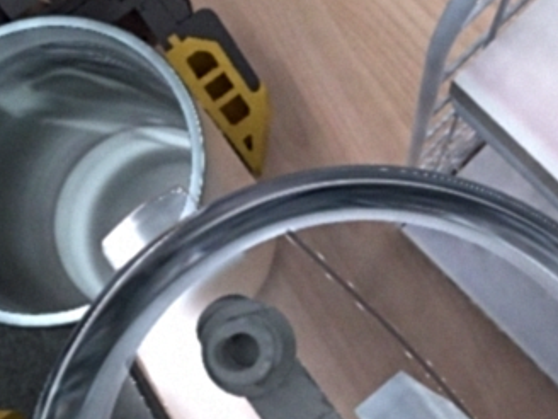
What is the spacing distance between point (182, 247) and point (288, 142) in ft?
0.89

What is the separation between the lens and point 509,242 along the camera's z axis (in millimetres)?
89

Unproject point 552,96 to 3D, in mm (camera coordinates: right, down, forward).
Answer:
(56, -23, 142)

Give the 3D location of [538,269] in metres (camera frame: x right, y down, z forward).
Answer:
(0.034, 0.008, 0.091)

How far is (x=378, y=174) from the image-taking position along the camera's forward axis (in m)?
0.09

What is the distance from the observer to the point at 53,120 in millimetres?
266

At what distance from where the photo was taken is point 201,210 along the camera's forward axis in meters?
0.09

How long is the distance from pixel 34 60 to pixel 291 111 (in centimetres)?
15.7

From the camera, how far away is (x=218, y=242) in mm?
93

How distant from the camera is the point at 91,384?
0.305ft

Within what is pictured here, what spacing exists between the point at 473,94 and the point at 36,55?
13.9 cm

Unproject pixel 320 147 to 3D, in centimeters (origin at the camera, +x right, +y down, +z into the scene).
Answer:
(2.1, -3.1, 35.7)

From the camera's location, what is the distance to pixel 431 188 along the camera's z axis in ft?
0.29

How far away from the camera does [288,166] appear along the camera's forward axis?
14.08 inches

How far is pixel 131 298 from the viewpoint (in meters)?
0.09

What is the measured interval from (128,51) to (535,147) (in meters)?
0.12
